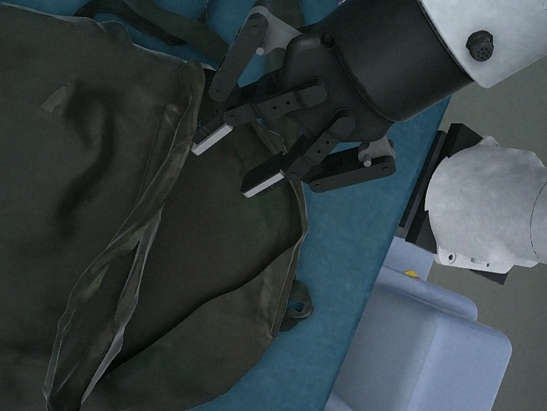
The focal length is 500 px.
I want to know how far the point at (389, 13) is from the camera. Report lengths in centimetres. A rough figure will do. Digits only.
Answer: 24
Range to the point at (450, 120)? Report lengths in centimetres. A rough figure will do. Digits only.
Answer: 175
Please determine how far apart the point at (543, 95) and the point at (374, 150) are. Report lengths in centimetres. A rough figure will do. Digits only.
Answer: 196
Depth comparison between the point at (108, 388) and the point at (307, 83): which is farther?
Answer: point at (108, 388)
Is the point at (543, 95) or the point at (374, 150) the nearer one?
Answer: point at (374, 150)
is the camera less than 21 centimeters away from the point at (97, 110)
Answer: no
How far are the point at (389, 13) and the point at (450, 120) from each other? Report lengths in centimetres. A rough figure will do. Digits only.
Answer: 162
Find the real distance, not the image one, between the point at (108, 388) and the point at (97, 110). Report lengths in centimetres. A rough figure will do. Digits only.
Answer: 26
